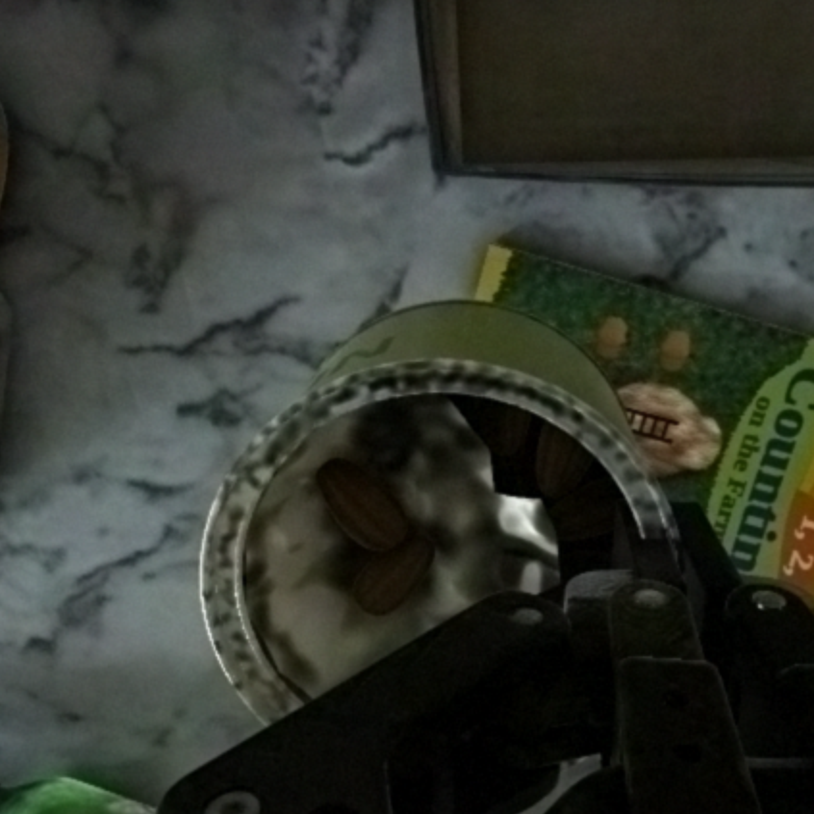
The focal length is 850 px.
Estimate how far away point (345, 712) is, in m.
0.095
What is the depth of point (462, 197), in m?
0.338
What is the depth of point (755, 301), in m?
0.353
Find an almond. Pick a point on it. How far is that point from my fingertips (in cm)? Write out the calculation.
Where the fingertips would meet: at (653, 545), depth ≈ 16.9 cm
Almond: at (399, 580), depth ≈ 16.7 cm
Forward = object depth − fingertip depth = 16.7 − 16.9 = -0.2 cm
Right of the fingertips ≈ -5.0 cm
Down from the fingertips ≈ 0.6 cm
Distance = √(forward² + right² + down²) = √((-0.2)² + (-5.0)² + 0.6²) = 5.0 cm
